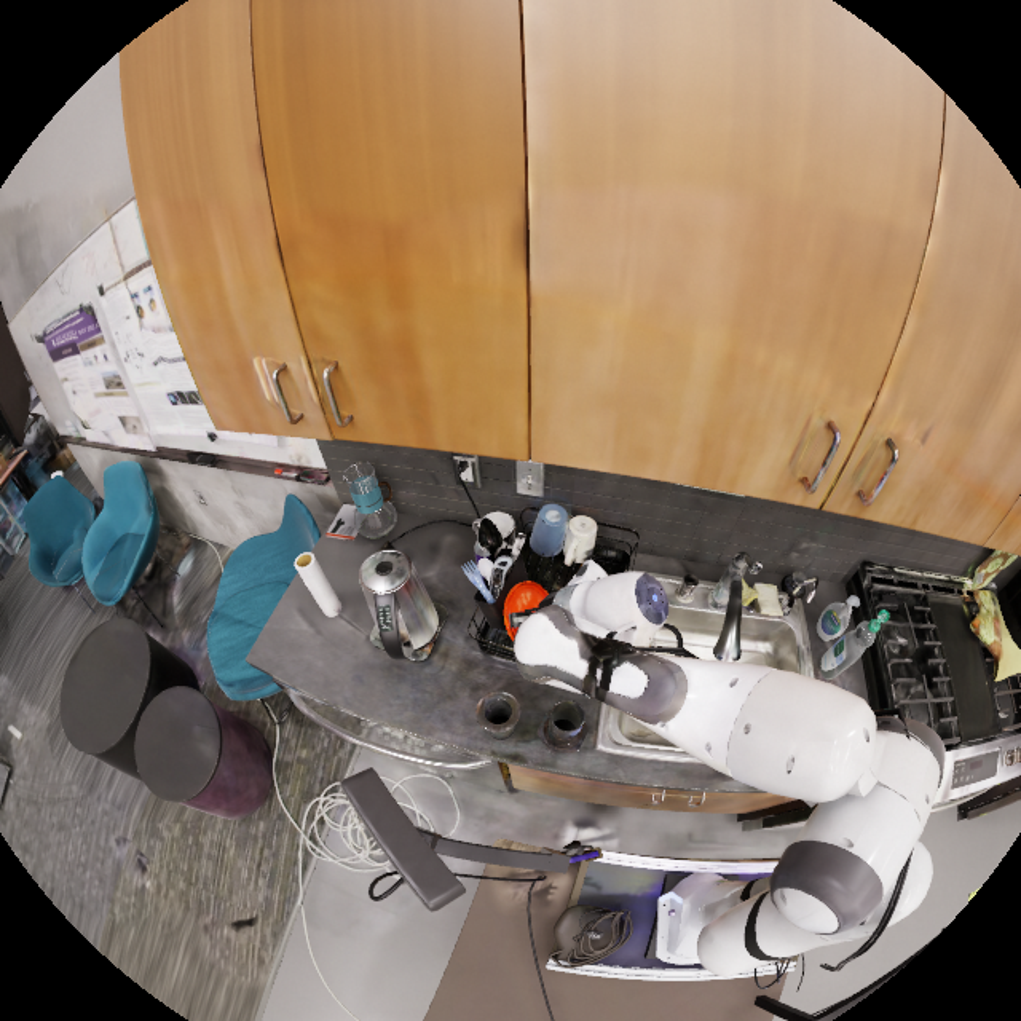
Question: Grasp planning: width of the silver kettle at column 385, row 571?
A. 258 millimetres B. 126 millimetres
Answer: B

Question: When you look at this photo, can you tell me which of the two, the clear dish soap bottle at column 838, row 662 or the cabinet door at column 241, row 358, is positioned farther away from the camera that took it?
A. the clear dish soap bottle B. the cabinet door
Answer: A

Question: Depth-wise, which is further back, the pouf at column 195, row 760 or the silver kettle at column 385, row 571?
A. the silver kettle B. the pouf
Answer: B

Question: Find the distance between the pouf at column 195, row 760 and the silver kettle at column 385, row 571.
A. 1225 millimetres B. 1867 millimetres
Answer: A

Question: Guess how far the white mug at column 573, row 546 is from the lens.
A. 973 millimetres B. 548 millimetres
Answer: A

